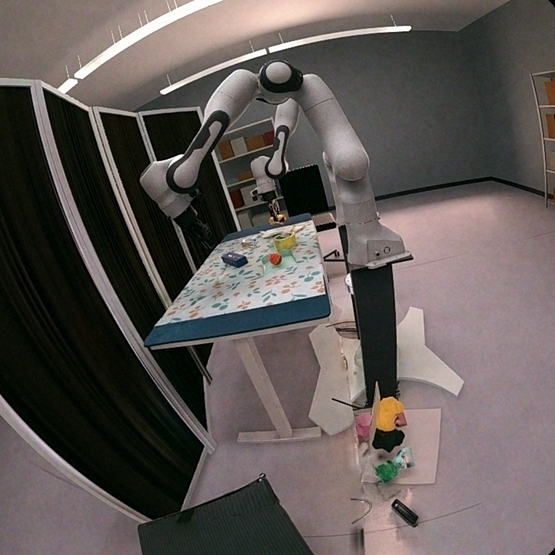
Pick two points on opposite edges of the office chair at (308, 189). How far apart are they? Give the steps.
True size ≈ 41.3 cm
Endpoints: (283, 196), (323, 186)
Size in the image = √((323 − 283)² + (196 − 186)²) = 41 px
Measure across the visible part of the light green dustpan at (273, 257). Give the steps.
True size ≈ 13.7 cm
Endpoints: (260, 262), (292, 252)
Size in the image = √((292 − 260)² + (262 − 252)²) = 34 px
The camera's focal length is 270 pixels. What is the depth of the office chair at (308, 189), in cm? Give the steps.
Depth = focal length × true size / size in the image = 270 × 41.3 / 41 = 272.0 cm
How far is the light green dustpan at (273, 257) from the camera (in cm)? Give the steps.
Depth = focal length × true size / size in the image = 270 × 13.7 / 34 = 108.8 cm
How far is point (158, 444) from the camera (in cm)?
84.5
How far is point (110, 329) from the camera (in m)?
0.799
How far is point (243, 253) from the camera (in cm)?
134.9
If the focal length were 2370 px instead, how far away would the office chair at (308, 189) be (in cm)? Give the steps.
Depth = focal length × true size / size in the image = 2370 × 41.3 / 41 = 2387.3 cm
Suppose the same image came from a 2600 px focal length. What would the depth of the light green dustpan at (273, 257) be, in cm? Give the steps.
Depth = focal length × true size / size in the image = 2600 × 13.7 / 34 = 1047.6 cm
